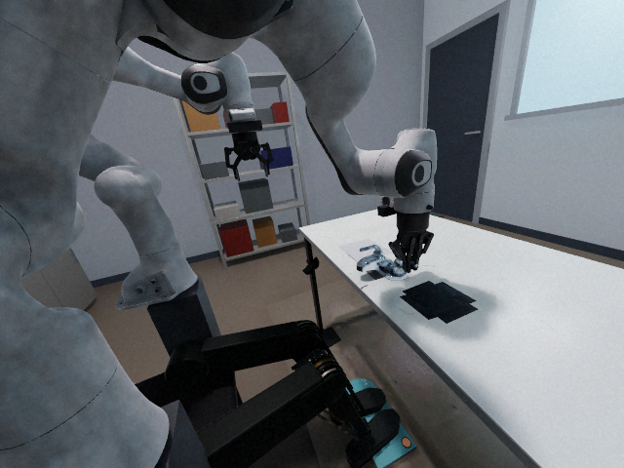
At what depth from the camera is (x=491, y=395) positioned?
0.348m

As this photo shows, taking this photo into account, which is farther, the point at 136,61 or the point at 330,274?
the point at 330,274

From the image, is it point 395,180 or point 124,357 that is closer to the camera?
point 395,180

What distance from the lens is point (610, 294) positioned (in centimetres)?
50.2

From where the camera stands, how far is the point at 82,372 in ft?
0.809

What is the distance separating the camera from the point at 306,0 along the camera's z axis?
0.742 ft

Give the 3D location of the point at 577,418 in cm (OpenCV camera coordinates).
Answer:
(36.0, 25.1, 30.9)

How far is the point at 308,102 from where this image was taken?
0.335m

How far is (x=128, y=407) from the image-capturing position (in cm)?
29.4

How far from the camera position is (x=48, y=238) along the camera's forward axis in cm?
23.8

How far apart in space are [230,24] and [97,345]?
36.1cm

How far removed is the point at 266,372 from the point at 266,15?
143.4cm

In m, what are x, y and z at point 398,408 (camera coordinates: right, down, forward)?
(0.381, 0.768, 1.004)

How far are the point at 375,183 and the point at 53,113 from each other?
1.416 ft

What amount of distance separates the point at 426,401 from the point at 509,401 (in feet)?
2.846

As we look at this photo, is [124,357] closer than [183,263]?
No

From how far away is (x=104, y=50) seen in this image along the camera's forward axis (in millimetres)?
186

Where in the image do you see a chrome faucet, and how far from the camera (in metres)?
(396, 272), 0.654 metres
